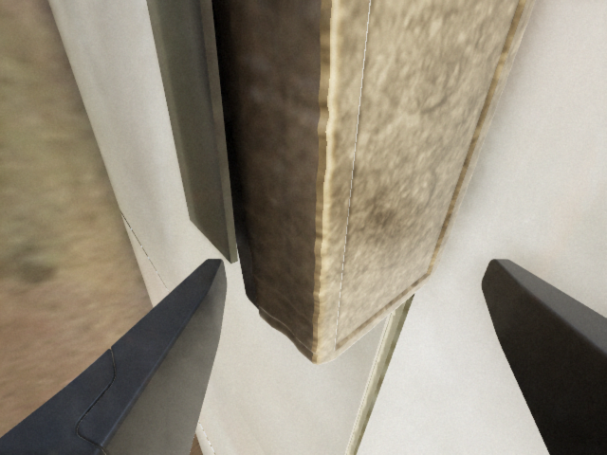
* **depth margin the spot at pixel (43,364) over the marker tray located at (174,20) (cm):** 105.8
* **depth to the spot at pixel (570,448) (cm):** 6.8
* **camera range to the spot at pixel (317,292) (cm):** 6.6
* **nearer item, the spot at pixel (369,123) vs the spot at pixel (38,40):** spot at pixel (369,123)
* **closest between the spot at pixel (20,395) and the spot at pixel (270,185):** spot at pixel (270,185)
